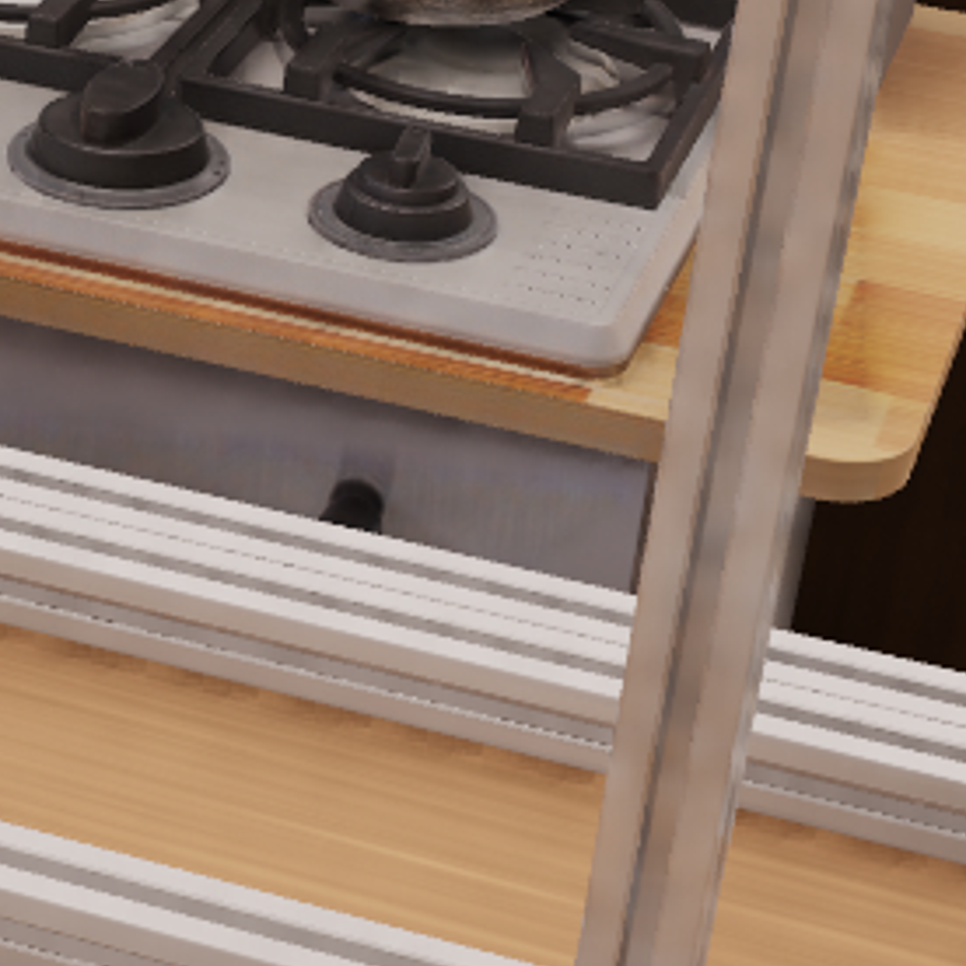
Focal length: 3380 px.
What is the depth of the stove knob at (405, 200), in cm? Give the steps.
True size ≈ 3.0 cm
Opposite edges: (361, 234), (450, 167)
Size in the image = √((450 − 361)² + (234 − 167)²) = 111 px
Distance from the camera = focal length × true size / size in the image = 3380 × 3.0 / 111 = 91.4 cm
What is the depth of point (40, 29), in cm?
93.7
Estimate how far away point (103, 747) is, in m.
0.700
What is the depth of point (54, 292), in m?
0.868
